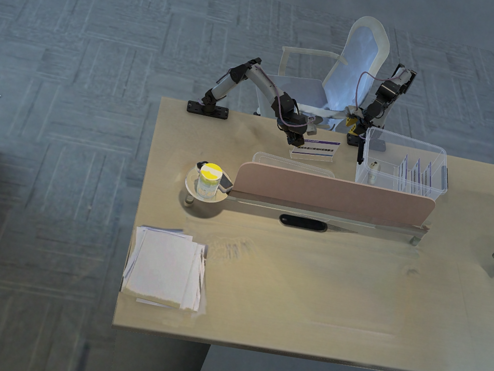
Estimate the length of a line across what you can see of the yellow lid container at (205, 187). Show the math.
Physical span ~ 7.8 cm
Endpoints: (197, 185), (216, 190)
Span in pixels = sqrt((216 - 197)**2 + (190 - 185)**2) = 20 px
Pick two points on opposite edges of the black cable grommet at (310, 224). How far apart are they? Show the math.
Physical span ~ 33.3 cm
Endpoints: (278, 218), (352, 232)
Span in pixels = sqrt((352 - 278)**2 + (232 - 218)**2) = 75 px
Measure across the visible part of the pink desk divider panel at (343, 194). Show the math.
Physical span ~ 82.0 cm
Endpoints: (236, 174), (431, 212)
Span in pixels = sqrt((431 - 236)**2 + (212 - 174)**2) = 199 px
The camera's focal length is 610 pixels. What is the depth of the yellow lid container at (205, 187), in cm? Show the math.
Depth = focal length * physical span / span in pixels = 610 * 7.8 / 20 = 237.9 cm
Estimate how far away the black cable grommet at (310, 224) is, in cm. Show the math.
Depth = focal length * physical span / span in pixels = 610 * 33.3 / 75 = 270.8 cm
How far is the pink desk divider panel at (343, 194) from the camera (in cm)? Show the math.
Depth = focal length * physical span / span in pixels = 610 * 82.0 / 199 = 251.4 cm
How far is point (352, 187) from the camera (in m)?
2.449
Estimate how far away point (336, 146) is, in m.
2.766
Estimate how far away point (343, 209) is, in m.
2.561
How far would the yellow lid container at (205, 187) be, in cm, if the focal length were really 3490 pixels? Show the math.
Depth = focal length * physical span / span in pixels = 3490 * 7.8 / 20 = 1361.1 cm
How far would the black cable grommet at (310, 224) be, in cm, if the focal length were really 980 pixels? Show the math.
Depth = focal length * physical span / span in pixels = 980 * 33.3 / 75 = 435.1 cm
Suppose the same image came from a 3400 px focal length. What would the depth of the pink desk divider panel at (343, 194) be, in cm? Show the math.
Depth = focal length * physical span / span in pixels = 3400 * 82.0 / 199 = 1401.0 cm
